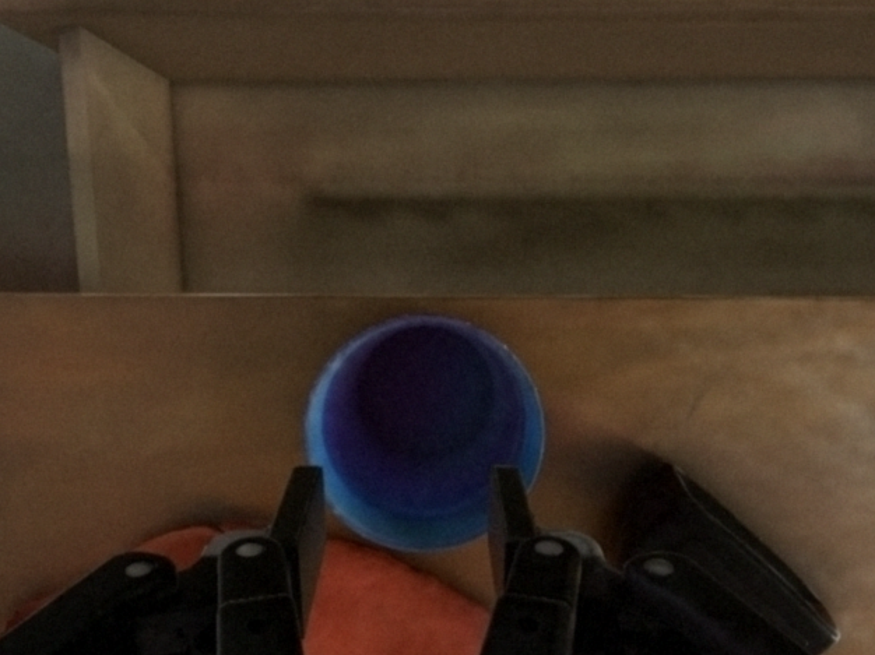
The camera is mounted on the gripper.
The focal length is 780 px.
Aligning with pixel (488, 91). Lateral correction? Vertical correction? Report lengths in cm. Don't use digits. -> right: five centimetres, up: eleven centimetres
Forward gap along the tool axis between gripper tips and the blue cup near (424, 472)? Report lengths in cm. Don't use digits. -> eleven centimetres
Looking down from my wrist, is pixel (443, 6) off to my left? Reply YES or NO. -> NO
